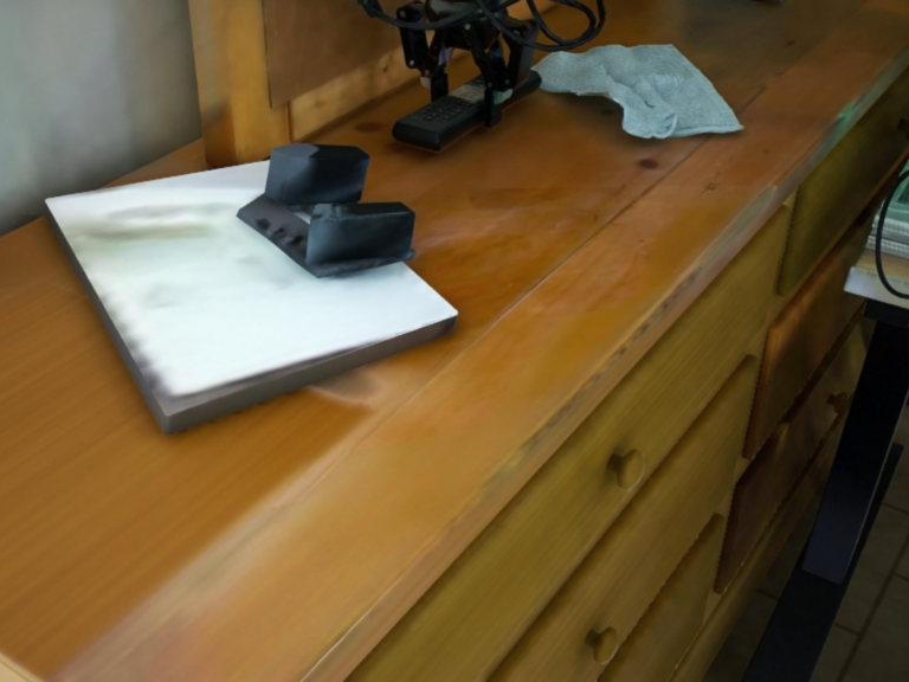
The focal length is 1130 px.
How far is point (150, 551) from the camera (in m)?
0.620
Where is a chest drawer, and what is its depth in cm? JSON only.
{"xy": [614, 573], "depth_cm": 102.1}
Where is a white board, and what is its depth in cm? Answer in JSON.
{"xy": [256, 326], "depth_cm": 77.6}
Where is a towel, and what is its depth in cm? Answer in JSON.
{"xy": [683, 102], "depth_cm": 111.6}
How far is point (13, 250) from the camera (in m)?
0.909
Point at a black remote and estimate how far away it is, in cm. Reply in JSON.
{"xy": [452, 118], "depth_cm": 103.6}
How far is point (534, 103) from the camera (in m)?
1.136
